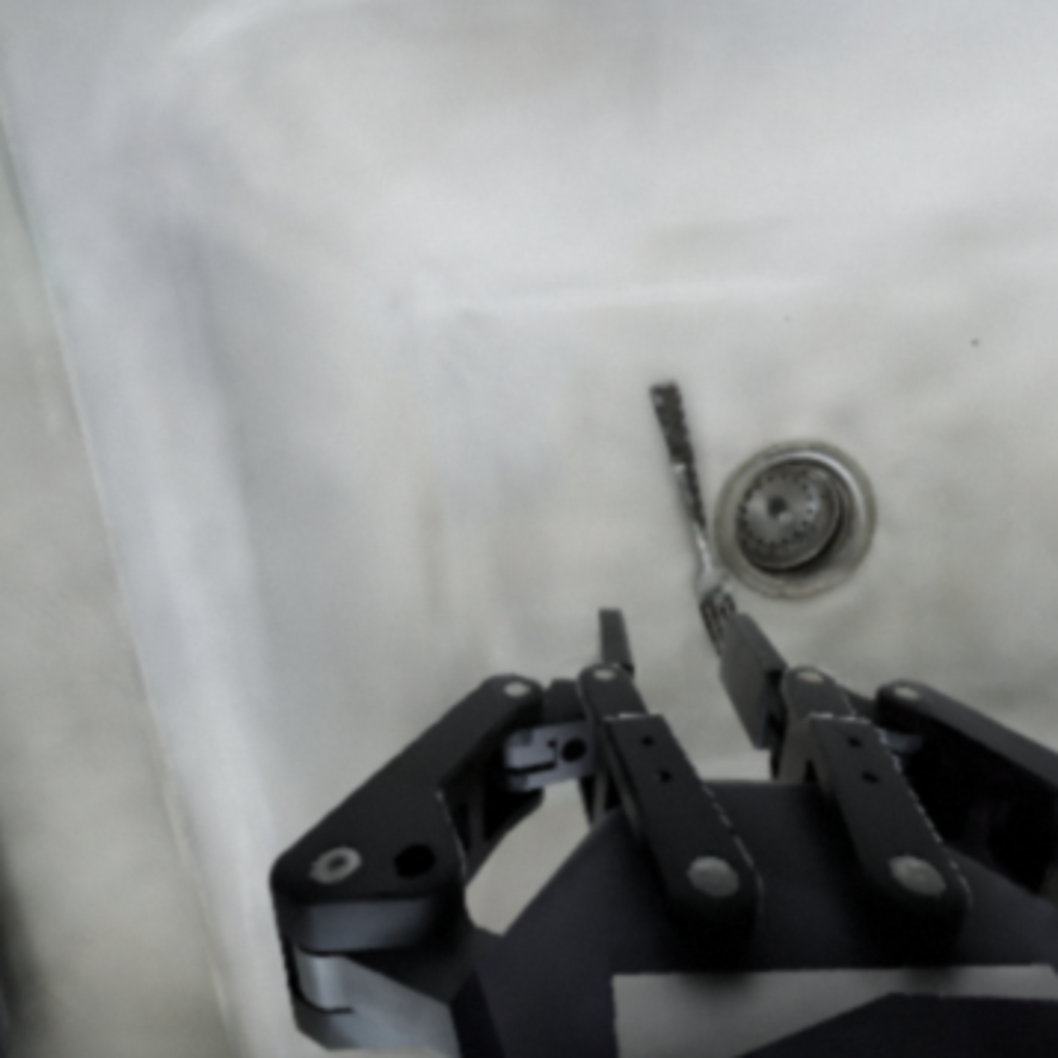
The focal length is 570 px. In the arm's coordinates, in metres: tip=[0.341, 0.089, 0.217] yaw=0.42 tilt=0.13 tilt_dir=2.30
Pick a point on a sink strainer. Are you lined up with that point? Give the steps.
Sink strainer: at (783, 517)
Going straight down, the gripper lands at: (627, 538)
Error right in the picture ≈ 0.117 m
Error up in the picture ≈ 0.017 m
Picture right, in the arm's axes = (cos(yaw), sin(yaw)) = (cos(0.42), sin(0.42)) = (0.913, 0.408)
Picture up, in the arm's axes = (-sin(yaw), cos(yaw)) = (-0.408, 0.913)
Move = error right · picture right + error up · picture up = 0.117 · (0.913, 0.408) + 0.017 · (-0.408, 0.913) = (0.100, 0.063) m
Goal = tip + move = (0.341, 0.089) + (0.100, 0.063) = (0.441, 0.152) m
Length of the move = √(0.100² + 0.063²) = 0.118 m
Lined up (within 0.02 m)? 0.118 ≥ 0.02, so no
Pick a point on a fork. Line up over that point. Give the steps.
Fork: at (706, 585)
Going straight down, the gripper lands at: (627, 538)
Error right in the picture ≈ 0.058 m
Error up in the picture ≈ -0.031 m
Picture right, in the arm's axes = (cos(yaw), sin(yaw)) = (cos(0.42), sin(0.42)) = (0.913, 0.408)
Picture up, in the arm's axes = (-sin(yaw), cos(yaw)) = (-0.408, 0.913)
Move = error right · picture right + error up · picture up = 0.058 · (0.913, 0.408) + (-0.031) · (-0.408, 0.913) = (0.066, -0.005) m
Goal = tip + move = (0.341, 0.089) + (0.066, -0.005) = (0.407, 0.084) m
Length of the move = √(0.066² + (-0.005)²) = 0.066 m
Lined up to begin with (within 0.02 m)? 0.066 ≥ 0.02, so no
